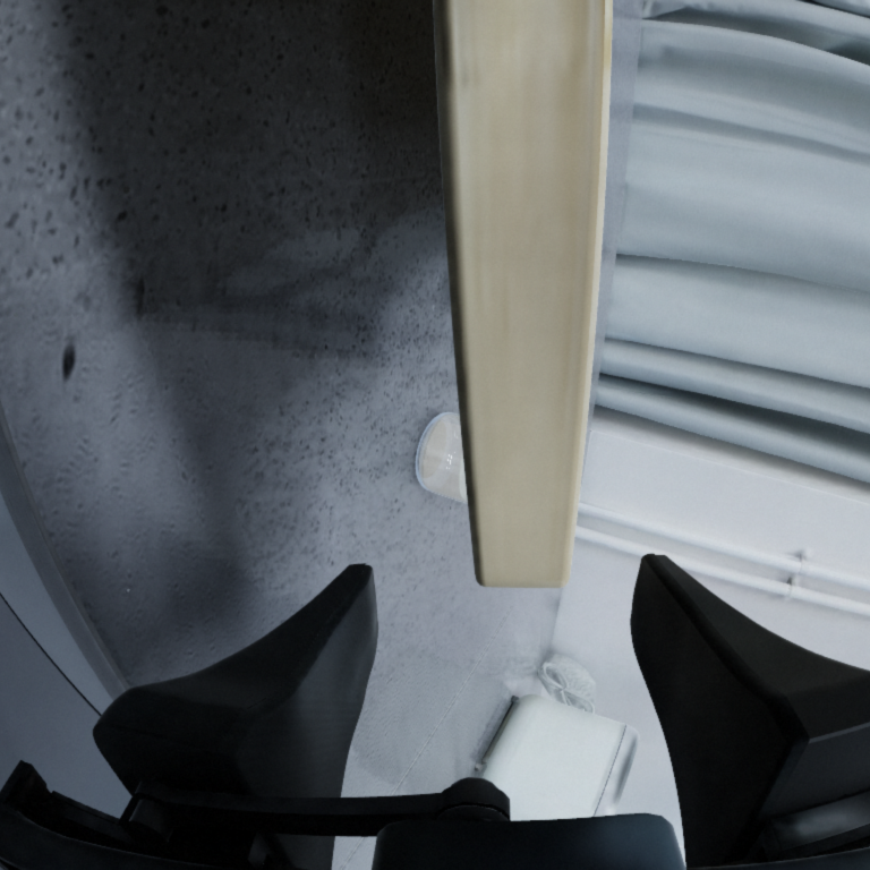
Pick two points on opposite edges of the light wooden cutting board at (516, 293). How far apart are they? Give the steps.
Actual size ≈ 1.6 cm
Edges: (449, 293), (598, 293)
Size in pixels = 598 - 449 = 149 px
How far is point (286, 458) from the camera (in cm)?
18.5
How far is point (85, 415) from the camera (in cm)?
10.6
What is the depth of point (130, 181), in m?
0.10
